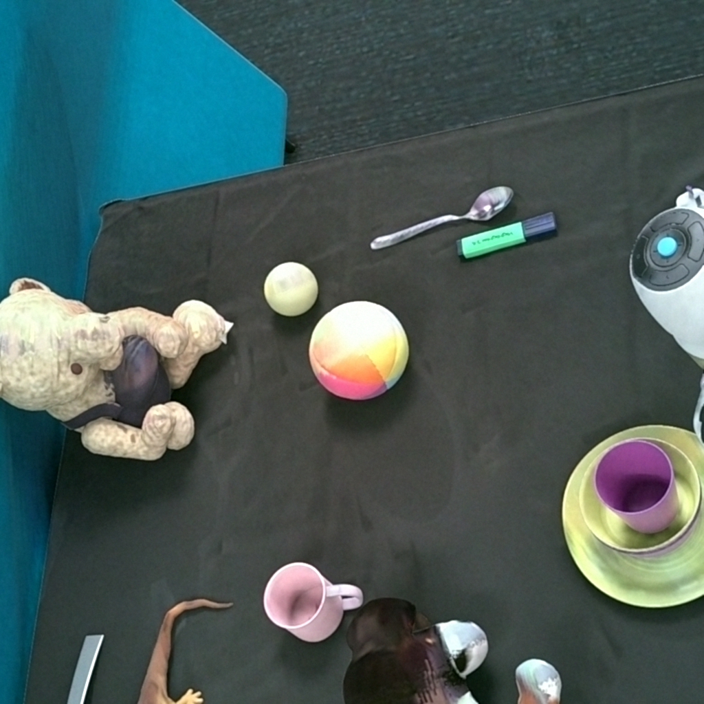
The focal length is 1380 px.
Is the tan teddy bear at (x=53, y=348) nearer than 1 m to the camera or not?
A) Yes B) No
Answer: B)
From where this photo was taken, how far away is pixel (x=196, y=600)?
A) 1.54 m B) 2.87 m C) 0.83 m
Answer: A)
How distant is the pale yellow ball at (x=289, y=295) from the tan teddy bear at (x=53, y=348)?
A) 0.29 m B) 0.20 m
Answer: A)
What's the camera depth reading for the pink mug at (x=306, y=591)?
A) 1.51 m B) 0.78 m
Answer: A)
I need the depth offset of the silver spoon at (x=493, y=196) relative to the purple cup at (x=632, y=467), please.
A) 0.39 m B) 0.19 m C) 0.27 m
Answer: C)
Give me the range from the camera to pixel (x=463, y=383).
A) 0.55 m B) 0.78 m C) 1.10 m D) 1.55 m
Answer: D)
